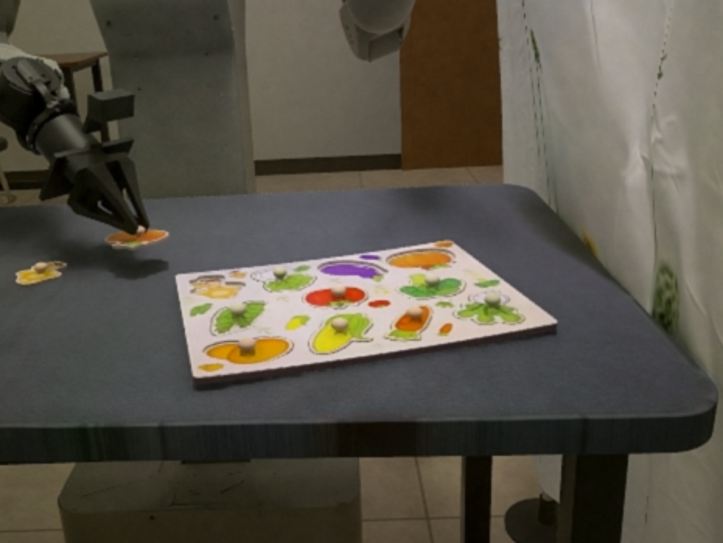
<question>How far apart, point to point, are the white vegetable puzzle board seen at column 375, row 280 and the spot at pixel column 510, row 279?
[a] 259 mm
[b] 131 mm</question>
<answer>b</answer>
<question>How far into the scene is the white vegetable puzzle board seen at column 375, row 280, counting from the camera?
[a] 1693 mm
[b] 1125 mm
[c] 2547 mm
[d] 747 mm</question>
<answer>d</answer>
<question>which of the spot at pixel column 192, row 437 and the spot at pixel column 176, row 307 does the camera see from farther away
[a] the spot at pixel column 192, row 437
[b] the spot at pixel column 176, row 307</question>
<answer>b</answer>
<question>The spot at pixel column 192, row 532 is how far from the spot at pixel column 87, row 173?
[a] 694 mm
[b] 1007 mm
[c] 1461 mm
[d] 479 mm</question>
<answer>a</answer>
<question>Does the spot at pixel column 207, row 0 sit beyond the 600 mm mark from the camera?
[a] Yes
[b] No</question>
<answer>a</answer>
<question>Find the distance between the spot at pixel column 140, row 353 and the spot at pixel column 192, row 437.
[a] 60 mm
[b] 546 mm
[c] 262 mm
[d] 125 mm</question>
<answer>d</answer>
